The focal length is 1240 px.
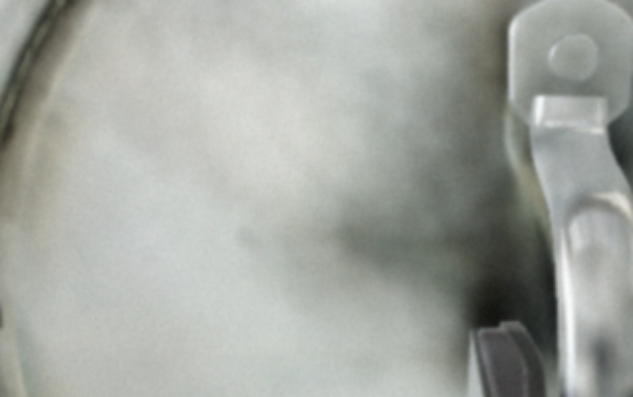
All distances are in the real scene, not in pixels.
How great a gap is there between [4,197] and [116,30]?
0.103 ft

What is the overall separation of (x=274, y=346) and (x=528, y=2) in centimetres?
6.3

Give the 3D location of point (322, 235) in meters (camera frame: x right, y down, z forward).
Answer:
(0.001, 0.005, 0.182)

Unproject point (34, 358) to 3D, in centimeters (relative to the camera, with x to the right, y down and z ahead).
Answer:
(-4.4, 2.5, 19.5)

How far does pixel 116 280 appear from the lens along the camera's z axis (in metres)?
0.189

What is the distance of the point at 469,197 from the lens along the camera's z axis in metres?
0.178

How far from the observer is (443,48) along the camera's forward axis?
0.174 meters

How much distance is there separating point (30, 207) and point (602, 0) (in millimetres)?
89

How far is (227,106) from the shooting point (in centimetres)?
17.9

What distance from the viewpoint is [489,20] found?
173mm

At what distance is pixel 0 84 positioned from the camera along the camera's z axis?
0.181 metres

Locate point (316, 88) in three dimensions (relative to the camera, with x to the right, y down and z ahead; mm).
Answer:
(0, -16, 177)

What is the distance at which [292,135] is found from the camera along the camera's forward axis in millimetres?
179

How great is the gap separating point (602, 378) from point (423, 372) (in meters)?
0.046

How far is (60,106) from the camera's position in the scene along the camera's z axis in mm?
184

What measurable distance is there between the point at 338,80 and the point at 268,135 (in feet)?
0.042

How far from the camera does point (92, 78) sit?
18.2 centimetres

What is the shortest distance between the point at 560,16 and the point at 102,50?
0.065m
